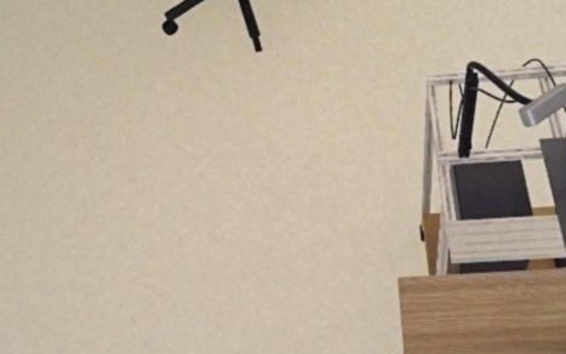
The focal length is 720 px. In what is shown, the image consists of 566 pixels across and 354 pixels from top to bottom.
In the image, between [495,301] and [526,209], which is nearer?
[495,301]

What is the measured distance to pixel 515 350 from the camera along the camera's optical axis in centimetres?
116.4

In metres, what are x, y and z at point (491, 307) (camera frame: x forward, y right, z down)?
(1.211, 0.355, 0.222)

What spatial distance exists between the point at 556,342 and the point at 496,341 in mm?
97

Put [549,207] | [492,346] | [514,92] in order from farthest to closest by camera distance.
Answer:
[549,207] → [492,346] → [514,92]

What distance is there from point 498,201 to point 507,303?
1.443 feet

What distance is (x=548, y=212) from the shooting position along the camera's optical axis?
191.0 cm

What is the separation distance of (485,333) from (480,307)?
0.157 feet

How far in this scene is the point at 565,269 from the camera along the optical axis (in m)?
1.231

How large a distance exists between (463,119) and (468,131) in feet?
0.152

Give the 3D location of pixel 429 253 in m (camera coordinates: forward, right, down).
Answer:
(1.891, 0.389, 0.204)

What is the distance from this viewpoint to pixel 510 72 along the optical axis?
1.503 m

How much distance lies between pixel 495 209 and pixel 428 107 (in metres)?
0.274

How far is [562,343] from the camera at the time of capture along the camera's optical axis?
3.803ft

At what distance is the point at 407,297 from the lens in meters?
1.243

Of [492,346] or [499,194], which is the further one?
[499,194]

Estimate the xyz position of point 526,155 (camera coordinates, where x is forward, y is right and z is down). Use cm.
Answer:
(138.6, 47.7, -4.1)

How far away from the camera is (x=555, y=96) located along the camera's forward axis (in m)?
1.000

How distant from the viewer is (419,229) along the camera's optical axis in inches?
83.02

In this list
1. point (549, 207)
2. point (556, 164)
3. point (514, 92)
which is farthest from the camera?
point (549, 207)

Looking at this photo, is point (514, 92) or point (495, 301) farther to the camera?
point (495, 301)

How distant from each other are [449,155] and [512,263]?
0.395 metres

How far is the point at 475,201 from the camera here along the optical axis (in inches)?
63.59
